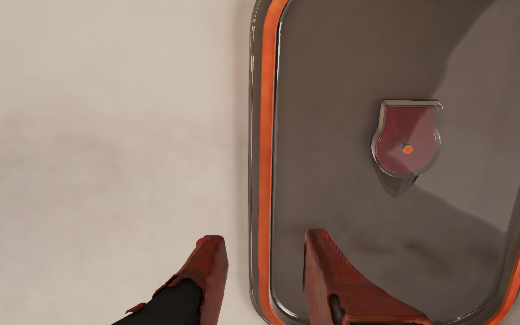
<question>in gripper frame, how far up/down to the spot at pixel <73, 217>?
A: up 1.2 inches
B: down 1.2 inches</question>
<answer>B</answer>
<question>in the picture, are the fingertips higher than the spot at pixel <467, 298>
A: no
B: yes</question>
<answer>B</answer>
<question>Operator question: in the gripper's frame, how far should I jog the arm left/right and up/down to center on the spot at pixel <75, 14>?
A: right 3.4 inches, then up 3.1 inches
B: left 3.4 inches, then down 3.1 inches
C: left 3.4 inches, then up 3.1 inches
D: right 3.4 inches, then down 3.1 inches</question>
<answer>C</answer>
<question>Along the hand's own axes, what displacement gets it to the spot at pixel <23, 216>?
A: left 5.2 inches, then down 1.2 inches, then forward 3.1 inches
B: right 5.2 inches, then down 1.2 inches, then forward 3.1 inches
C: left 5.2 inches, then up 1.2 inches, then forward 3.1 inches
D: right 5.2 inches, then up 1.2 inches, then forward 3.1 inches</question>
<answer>A</answer>
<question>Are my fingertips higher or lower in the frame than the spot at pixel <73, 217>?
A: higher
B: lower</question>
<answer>B</answer>
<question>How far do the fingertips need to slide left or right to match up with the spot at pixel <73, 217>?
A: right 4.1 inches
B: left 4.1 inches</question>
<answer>B</answer>
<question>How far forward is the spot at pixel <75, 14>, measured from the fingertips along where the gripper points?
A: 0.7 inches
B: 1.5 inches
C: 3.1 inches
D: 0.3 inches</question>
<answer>C</answer>
